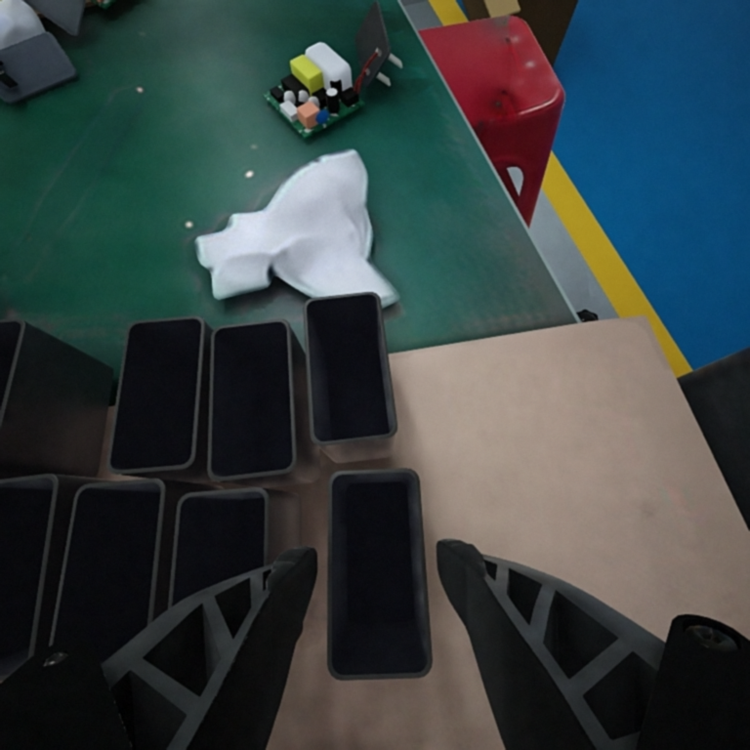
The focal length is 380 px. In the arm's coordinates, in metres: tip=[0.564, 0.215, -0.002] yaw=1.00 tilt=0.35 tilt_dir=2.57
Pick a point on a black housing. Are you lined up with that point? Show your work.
Black housing: pixel (359, 584)
Spot straight below the gripper: (379, 551)
Error right in the picture: about -0.009 m
Error up in the picture: about -0.012 m
Picture right, in the arm's axes = (cos(yaw), sin(yaw)) = (cos(1.00), sin(1.00)) = (0.540, 0.841)
Picture up, in the arm's axes = (-sin(yaw), cos(yaw)) = (-0.841, 0.540)
Move = error right * picture right + error up * picture up = -0.009 * (0.540, 0.841) + (-0.012) * (-0.841, 0.540) = (0.005, -0.014) m
New position = tip + move = (0.564, 0.215) + (0.005, -0.014) = (0.569, 0.201) m
Length of the move = sqrt(0.005^2 + (-0.014)^2) = 0.015 m
Lined up (within 0.02 m)? 0.015 < 0.02, so yes
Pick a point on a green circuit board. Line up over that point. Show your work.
Green circuit board: pixel (308, 107)
Spot straight below the gripper: (379, 551)
Error right in the picture: about -0.034 m
Error up in the picture: about 0.249 m
Picture right, in the arm's axes = (cos(yaw), sin(yaw)) = (cos(1.00), sin(1.00)) = (0.540, 0.841)
Picture up, in the arm's axes = (-sin(yaw), cos(yaw)) = (-0.841, 0.540)
Move = error right * picture right + error up * picture up = -0.034 * (0.540, 0.841) + 0.249 * (-0.841, 0.540) = (-0.228, 0.106) m
New position = tip + move = (0.564, 0.215) + (-0.228, 0.106) = (0.336, 0.321) m
Length of the move = sqrt((-0.228)^2 + 0.106^2) = 0.251 m
Lined up before moving (within 0.02 m)? 0.251 >= 0.02, so no
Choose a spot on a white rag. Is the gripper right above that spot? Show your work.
White rag: pixel (326, 209)
Spot straight below the gripper: (379, 551)
Error right in the picture: about -0.021 m
Error up in the picture: about 0.160 m
Picture right, in the arm's axes = (cos(yaw), sin(yaw)) = (cos(1.00), sin(1.00)) = (0.540, 0.841)
Picture up, in the arm's axes = (-sin(yaw), cos(yaw)) = (-0.841, 0.540)
Move = error right * picture right + error up * picture up = -0.021 * (0.540, 0.841) + 0.160 * (-0.841, 0.540) = (-0.146, 0.069) m
New position = tip + move = (0.564, 0.215) + (-0.146, 0.069) = (0.418, 0.284) m
Length of the move = sqrt((-0.146)^2 + 0.069^2) = 0.161 m
Lined up (within 0.02 m)? 0.161 >= 0.02, so no
